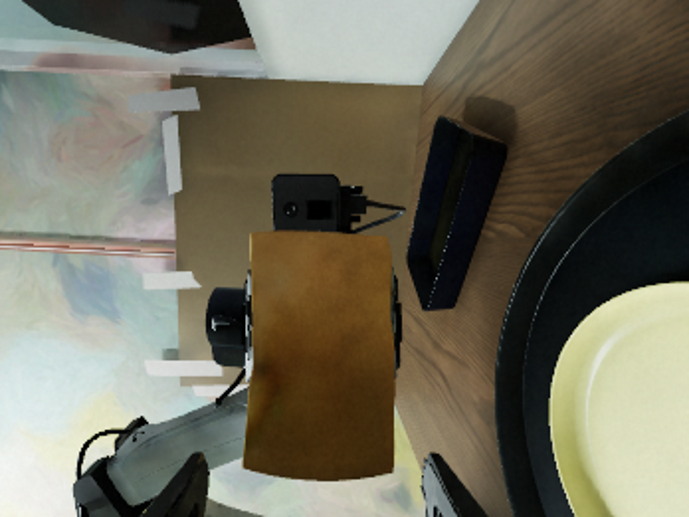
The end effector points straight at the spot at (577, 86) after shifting 0.225 m to the right and 0.120 m up.
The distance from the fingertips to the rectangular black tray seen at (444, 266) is 0.414 m.
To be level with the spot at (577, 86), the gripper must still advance 0.269 m.
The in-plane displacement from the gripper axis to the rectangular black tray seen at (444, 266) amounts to 0.180 m to the right and 0.096 m down.
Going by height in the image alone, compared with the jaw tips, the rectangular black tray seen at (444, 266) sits higher.
